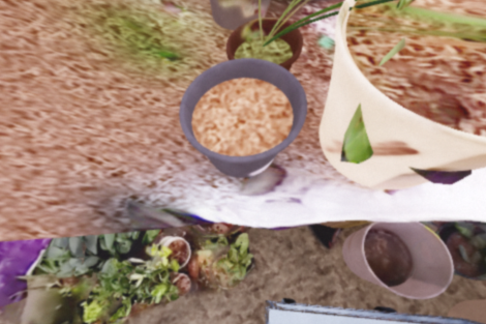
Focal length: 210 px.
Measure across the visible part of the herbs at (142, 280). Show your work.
Actual size ≈ 49.5 cm
Edge pixels: (76, 303), (178, 268)
Apparent size = √((178 - 76)² + (303 - 268)²) = 108 px
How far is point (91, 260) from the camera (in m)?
0.93
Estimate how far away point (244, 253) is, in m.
0.82
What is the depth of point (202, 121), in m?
0.23
